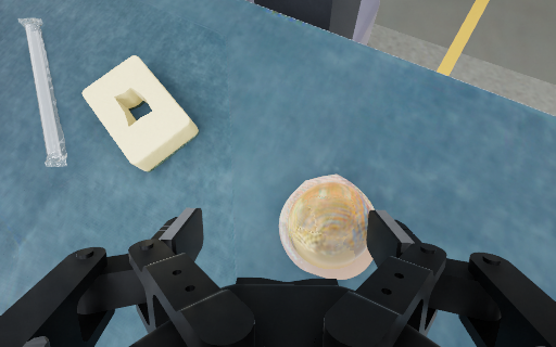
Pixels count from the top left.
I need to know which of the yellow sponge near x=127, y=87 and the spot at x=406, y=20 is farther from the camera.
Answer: the spot at x=406, y=20
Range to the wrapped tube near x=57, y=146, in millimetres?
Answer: 306 mm
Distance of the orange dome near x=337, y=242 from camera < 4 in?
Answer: no
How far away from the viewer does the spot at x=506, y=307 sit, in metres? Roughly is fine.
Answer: 0.08 m
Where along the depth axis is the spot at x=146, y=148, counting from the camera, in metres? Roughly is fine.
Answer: 0.28 m
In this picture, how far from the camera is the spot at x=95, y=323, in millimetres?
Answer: 94 mm
